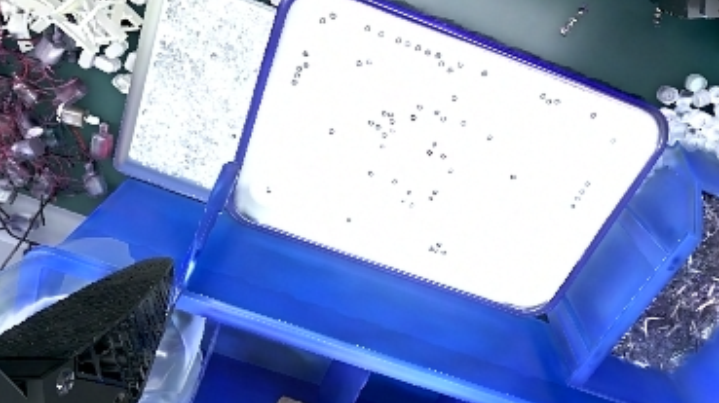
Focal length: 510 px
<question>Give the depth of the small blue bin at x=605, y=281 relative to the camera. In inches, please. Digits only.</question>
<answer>17</answer>
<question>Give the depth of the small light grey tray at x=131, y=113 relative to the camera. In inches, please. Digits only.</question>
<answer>15</answer>
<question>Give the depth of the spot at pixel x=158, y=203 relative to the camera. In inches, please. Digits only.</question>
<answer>16</answer>
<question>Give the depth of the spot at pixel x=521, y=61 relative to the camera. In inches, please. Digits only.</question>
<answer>14</answer>
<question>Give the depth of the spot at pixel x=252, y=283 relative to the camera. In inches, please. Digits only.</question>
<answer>15</answer>
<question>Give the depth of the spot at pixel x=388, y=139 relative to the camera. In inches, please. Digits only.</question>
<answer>16</answer>
